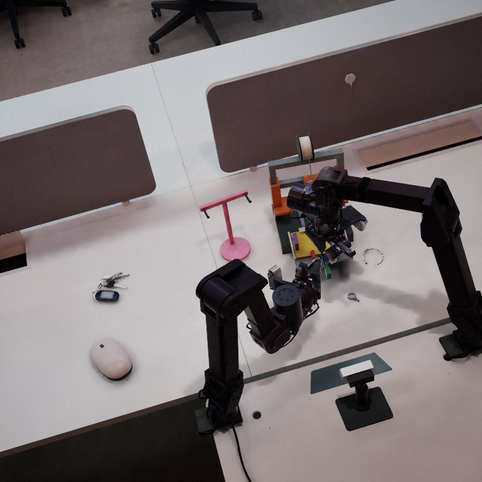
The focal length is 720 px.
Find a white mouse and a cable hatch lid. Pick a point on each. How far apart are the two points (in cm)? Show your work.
White mouse: at (113, 357), depth ≈ 174.0 cm
Cable hatch lid: at (391, 154), depth ≈ 216.4 cm
Difference across the image ≈ 93.7 cm
Depth difference = 216.4 − 174.0 = 42.4 cm
Straight-line distance = √(difference across the image² + depth difference²) = √(93.7² + 42.4²) = 102.8 cm
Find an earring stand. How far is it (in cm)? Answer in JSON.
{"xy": [243, 248], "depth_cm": 197.0}
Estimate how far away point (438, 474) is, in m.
1.489
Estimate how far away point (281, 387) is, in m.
1.685
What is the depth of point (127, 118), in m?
1.935
